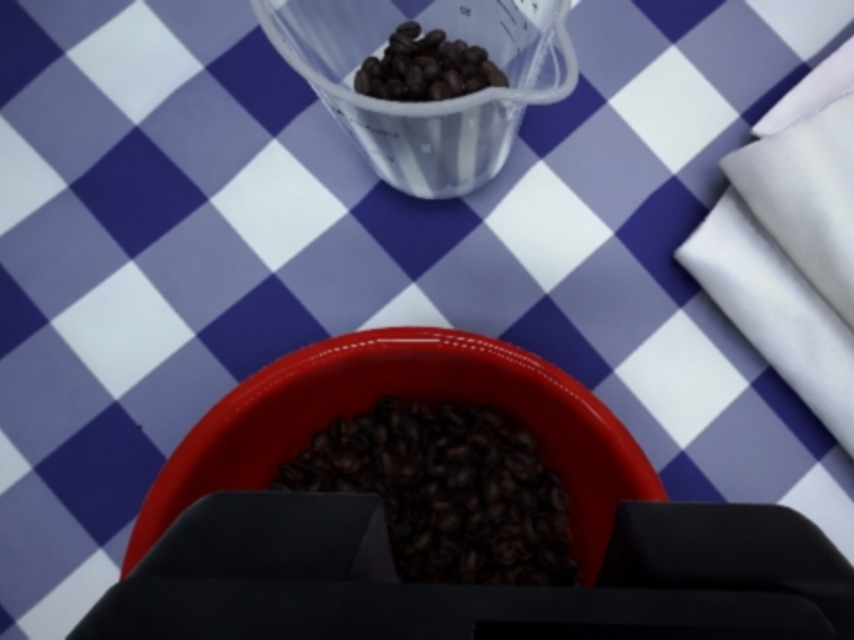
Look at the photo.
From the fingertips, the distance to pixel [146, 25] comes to 26.5 centimetres.
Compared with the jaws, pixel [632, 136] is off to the right.
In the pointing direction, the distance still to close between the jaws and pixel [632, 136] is 11.1 centimetres.
